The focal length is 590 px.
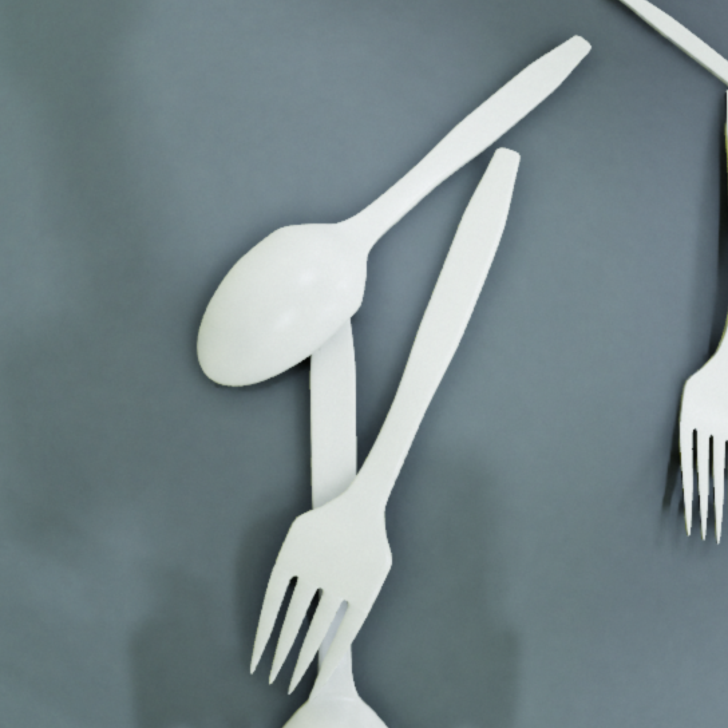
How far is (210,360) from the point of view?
154mm

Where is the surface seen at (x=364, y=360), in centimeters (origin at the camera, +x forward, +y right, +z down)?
(16.1, 0.0, -0.1)

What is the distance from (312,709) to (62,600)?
3.03 inches

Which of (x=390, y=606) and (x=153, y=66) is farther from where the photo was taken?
(x=153, y=66)

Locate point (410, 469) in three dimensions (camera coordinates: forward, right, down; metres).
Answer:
(0.158, 0.013, 0.028)

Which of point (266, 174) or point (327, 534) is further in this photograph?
point (266, 174)

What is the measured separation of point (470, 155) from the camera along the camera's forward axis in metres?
0.169

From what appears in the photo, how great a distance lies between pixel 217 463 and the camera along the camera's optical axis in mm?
154

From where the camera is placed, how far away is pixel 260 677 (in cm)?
14.6

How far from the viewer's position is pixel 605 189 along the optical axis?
176 millimetres

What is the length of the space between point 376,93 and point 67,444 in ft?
0.467

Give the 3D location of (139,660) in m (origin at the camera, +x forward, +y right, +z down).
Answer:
(0.144, -0.062, 0.083)

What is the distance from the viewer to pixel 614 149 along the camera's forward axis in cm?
17.9

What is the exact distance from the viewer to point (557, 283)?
0.169m

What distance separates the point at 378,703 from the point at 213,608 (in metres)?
0.053

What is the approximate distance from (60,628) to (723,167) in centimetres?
26.6

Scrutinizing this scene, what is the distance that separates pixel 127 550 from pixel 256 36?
16.7cm

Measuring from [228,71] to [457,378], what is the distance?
0.121 meters

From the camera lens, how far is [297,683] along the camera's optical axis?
0.459 ft

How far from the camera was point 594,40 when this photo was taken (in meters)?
0.187
